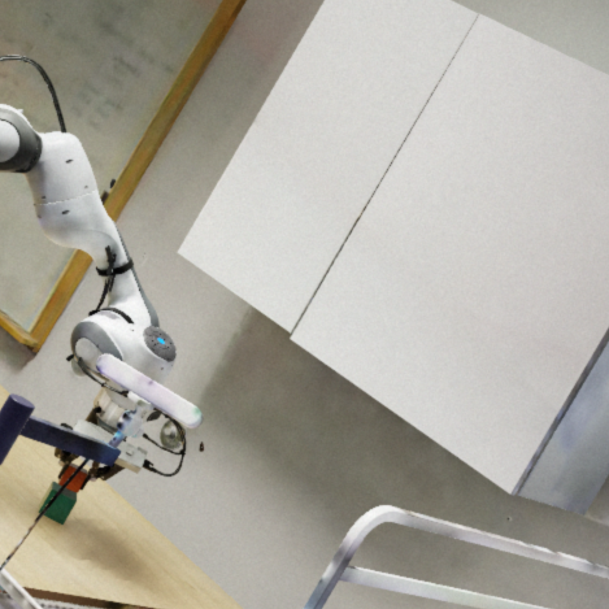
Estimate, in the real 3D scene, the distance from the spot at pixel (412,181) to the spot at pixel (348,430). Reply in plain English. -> The straight-line distance between the spot at pixel (412,181) and the spot at pixel (348,430) is 0.62 metres.
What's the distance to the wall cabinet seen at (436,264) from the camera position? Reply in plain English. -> From the viewpoint of this photo, the wall cabinet seen at (436,264) is 2.98 metres away.
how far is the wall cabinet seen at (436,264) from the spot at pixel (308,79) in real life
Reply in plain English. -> From the spot at pixel (308,79) to the wall cabinet seen at (436,264) it is 0.56 metres.
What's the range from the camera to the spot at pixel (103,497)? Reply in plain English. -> The distance from the camera to the spot at pixel (103,497) is 3.13 metres.
